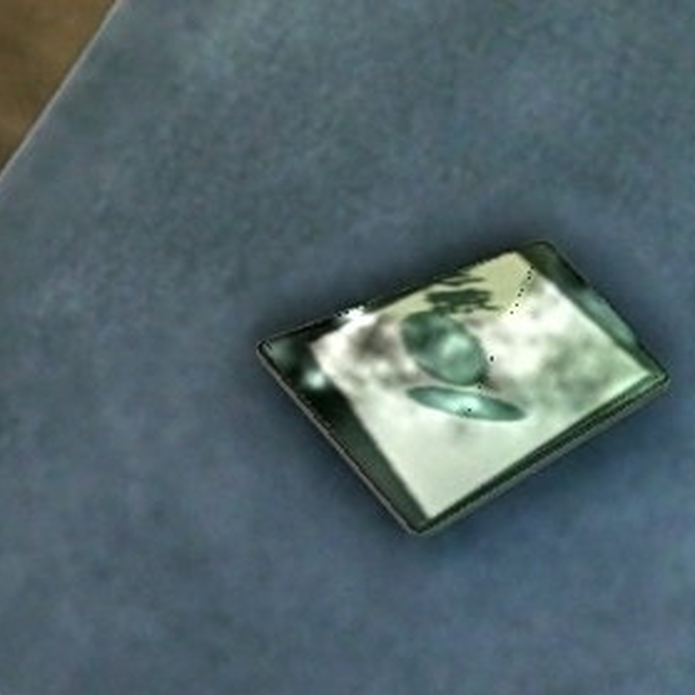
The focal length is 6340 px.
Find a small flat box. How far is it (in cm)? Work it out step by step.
Pixel: (392, 369)
Endpoints: (334, 446), (592, 286)
Size in pixels = √((592 − 334)² + (446 − 286)²) = 304 px
Physical size ≈ 4.9 cm
Distance = focal length × physical size / size in pixels = 6340 × 4.9 / 304 = 102.2 cm
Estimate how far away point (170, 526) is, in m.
1.01
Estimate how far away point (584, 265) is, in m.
1.02
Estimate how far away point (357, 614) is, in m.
1.01
